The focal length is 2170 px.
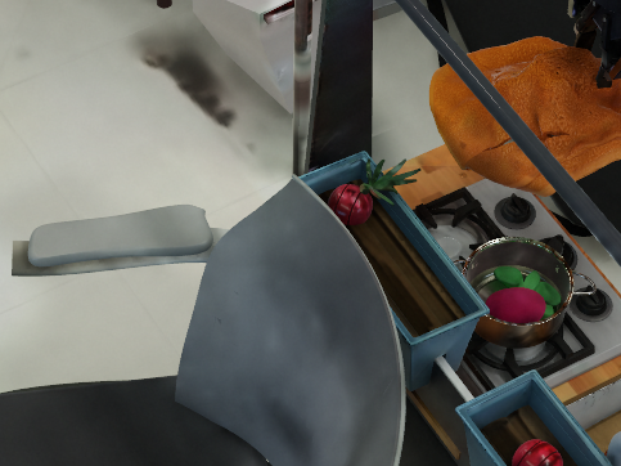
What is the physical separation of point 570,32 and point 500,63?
1.046 metres

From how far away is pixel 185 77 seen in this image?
11.671ft

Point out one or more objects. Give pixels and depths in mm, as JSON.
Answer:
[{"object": "red toy", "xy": [532, 457], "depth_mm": 2237}, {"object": "stove knob", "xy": [590, 308], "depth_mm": 2531}]

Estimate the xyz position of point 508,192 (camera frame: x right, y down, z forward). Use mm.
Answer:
(242, -50, 2654)

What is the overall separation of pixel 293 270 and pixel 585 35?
41.9 centimetres

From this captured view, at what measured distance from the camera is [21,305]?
3.260m

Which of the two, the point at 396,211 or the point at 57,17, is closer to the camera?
the point at 396,211

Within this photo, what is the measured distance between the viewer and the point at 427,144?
3477 millimetres

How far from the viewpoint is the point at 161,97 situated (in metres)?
3.530

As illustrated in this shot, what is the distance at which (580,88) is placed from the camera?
94.76 inches

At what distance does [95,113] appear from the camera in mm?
3504

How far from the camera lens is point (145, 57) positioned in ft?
11.759

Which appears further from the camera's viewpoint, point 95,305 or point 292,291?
point 95,305

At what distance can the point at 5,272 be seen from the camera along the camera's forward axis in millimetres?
3299

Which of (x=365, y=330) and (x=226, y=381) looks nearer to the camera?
(x=365, y=330)

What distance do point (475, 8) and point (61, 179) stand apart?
0.739 m

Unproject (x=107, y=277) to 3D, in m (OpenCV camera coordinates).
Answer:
(-0.309, 0.068, 3.297)

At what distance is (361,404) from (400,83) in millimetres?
1327
